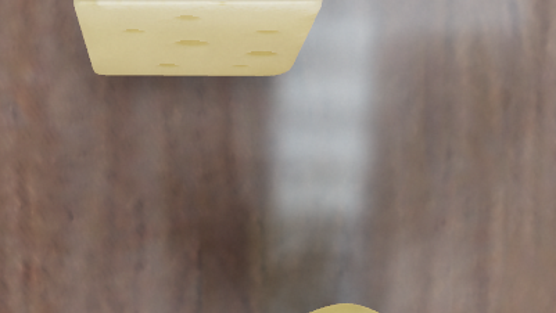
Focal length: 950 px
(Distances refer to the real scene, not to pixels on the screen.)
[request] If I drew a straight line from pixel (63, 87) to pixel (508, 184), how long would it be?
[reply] 3.9 inches
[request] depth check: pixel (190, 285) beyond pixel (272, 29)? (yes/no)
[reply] Yes
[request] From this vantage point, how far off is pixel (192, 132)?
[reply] 8.1 inches
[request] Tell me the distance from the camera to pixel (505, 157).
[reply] 8.1 inches
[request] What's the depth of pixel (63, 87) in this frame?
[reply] 8.0 inches
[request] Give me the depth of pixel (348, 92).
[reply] 7.9 inches
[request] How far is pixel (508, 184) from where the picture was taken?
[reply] 8.2 inches
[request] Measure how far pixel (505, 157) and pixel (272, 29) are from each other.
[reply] 3.0 inches
